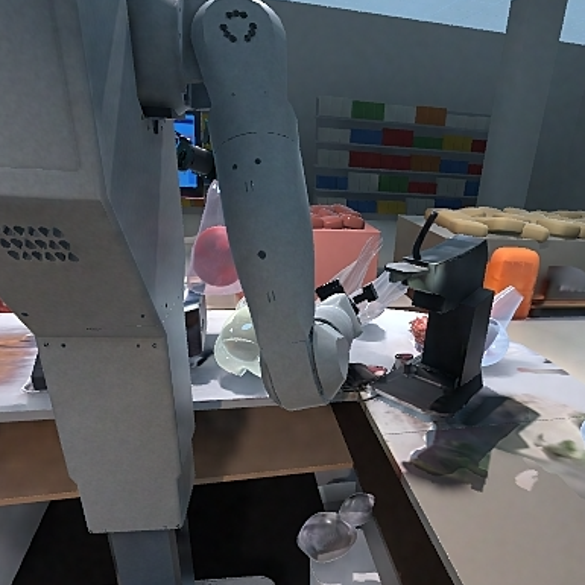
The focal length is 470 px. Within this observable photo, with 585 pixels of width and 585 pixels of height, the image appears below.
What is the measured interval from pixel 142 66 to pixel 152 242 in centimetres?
20.8

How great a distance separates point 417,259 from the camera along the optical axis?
3.176ft

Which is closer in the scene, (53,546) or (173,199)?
(173,199)

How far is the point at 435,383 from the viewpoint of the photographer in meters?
1.132

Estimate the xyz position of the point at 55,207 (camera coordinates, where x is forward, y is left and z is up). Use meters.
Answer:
(0.526, 0.231, 0.079)

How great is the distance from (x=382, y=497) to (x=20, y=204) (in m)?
0.958

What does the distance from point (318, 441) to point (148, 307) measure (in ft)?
2.696

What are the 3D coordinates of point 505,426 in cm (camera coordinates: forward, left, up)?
(98.2, -48.8, -30.5)

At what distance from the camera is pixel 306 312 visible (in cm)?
59.4

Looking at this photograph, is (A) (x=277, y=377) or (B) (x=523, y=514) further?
(B) (x=523, y=514)

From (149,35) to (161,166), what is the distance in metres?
0.173

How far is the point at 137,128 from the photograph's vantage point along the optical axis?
64.3 centimetres

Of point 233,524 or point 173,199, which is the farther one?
point 233,524

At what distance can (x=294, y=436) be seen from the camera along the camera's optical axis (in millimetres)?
1355

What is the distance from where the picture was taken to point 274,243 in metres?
0.592

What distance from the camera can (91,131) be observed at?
502 millimetres

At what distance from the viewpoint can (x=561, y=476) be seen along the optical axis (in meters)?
0.810
